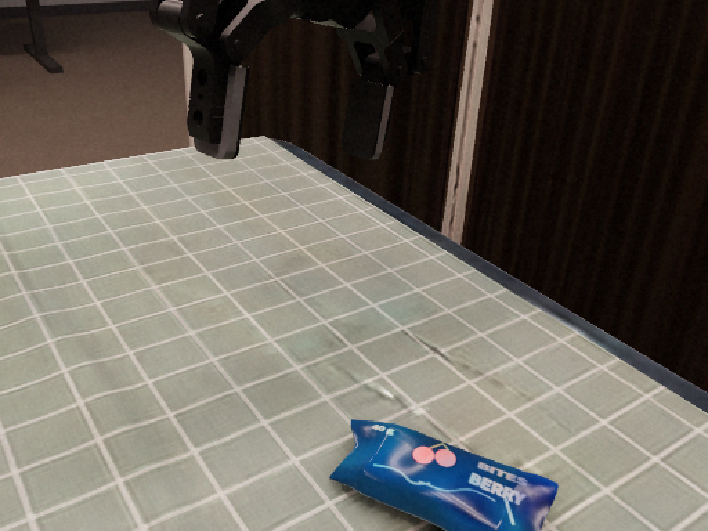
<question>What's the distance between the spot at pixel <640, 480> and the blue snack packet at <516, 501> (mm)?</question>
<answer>About 98 mm</answer>
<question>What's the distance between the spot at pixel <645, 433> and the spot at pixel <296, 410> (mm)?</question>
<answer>About 228 mm</answer>
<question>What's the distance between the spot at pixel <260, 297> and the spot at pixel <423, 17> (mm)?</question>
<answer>About 297 mm</answer>
